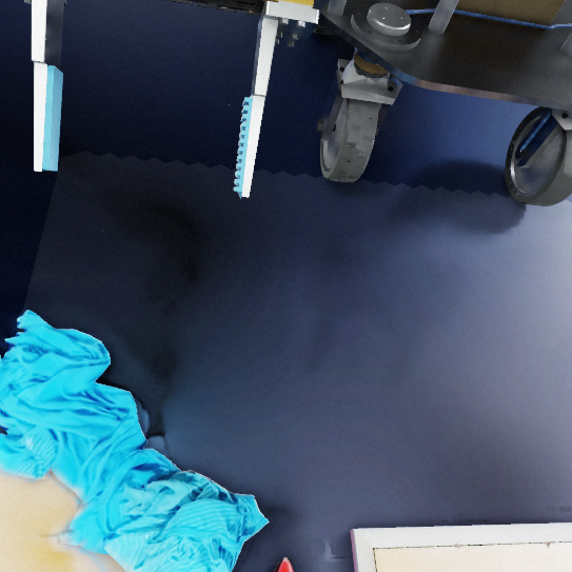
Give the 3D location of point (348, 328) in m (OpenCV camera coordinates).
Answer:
(0.086, 0.058, 0.731)

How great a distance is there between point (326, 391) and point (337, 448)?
0.072m

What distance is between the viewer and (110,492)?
544 millimetres

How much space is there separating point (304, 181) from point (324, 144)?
0.075 m

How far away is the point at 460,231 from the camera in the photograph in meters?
0.872

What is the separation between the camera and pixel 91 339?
2.086ft

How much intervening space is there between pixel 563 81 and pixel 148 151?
1.967 feet

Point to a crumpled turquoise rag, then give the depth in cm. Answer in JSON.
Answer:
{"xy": [194, 537], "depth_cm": 52.0}

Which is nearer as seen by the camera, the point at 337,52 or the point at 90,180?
the point at 90,180

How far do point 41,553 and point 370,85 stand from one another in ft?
2.273

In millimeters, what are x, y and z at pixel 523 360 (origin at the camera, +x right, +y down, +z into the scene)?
(338, 107, 761)

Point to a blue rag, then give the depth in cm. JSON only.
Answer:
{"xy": [52, 365], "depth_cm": 60.3}

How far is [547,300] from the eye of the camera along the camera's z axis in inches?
32.68

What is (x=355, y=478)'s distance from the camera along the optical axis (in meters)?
0.624

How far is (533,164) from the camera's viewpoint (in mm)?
879

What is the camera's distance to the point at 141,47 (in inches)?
37.77

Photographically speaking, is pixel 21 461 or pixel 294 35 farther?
pixel 21 461

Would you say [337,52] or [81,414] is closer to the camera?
[81,414]

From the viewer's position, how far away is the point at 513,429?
701mm
